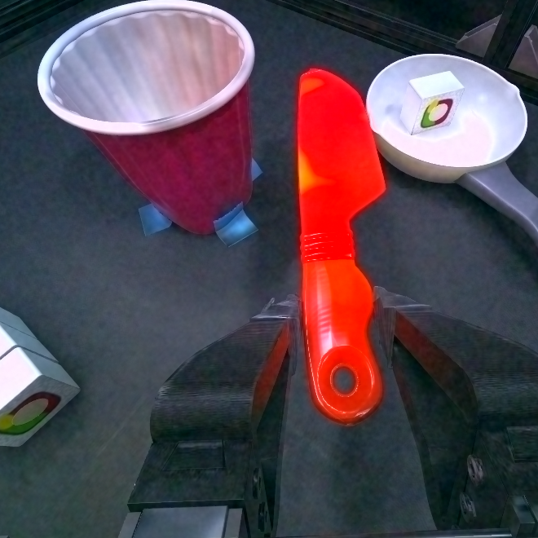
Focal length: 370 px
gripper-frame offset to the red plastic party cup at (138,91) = 11.4 cm left, 6.7 cm up, 12.6 cm forward
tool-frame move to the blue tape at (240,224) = 5.8 cm left, 1.9 cm down, 11.8 cm forward
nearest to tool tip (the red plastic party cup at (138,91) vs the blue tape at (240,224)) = blue tape
